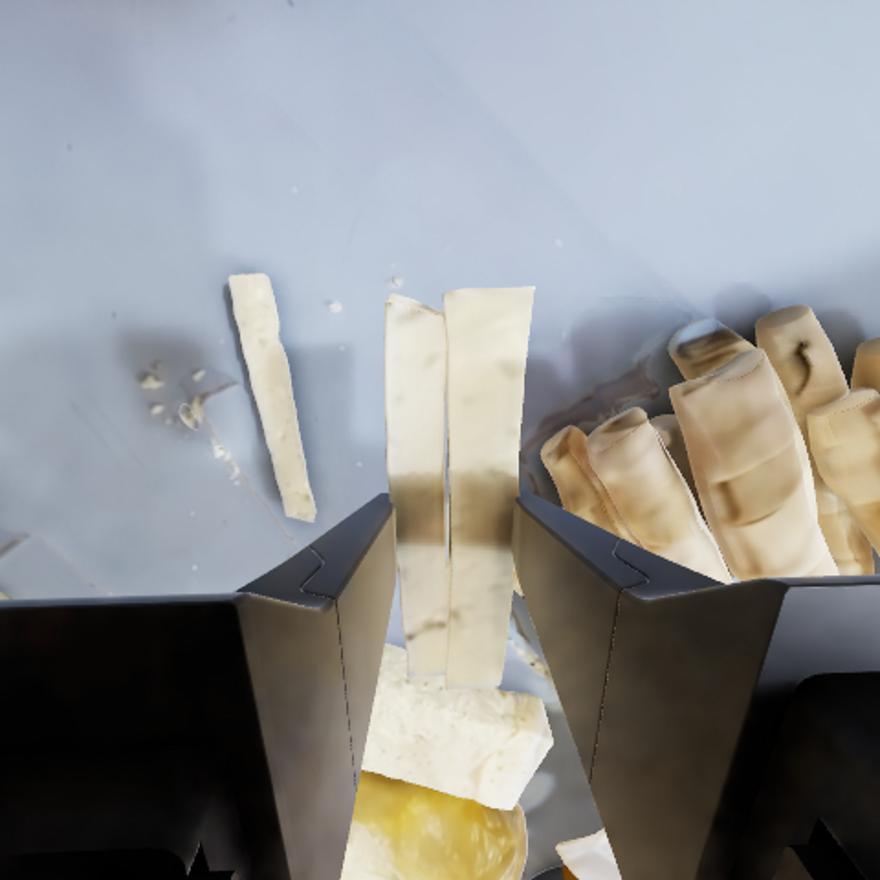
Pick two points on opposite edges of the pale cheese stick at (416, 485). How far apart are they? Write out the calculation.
True size ≈ 1.2 cm
Edges: (389, 486), (445, 485)
Size in the image = sqrt((445 - 389)^2 + (486 - 485)^2) = 56 px
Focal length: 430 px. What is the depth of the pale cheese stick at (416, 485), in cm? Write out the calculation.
Depth = focal length * true size / size in the image = 430 * 1.2 / 56 = 9.2 cm
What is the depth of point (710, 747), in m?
0.042
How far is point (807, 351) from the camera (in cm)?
16.0
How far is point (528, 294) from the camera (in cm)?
8.3
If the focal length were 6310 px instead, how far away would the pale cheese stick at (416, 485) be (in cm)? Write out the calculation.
Depth = focal length * true size / size in the image = 6310 * 1.2 / 56 = 135.2 cm
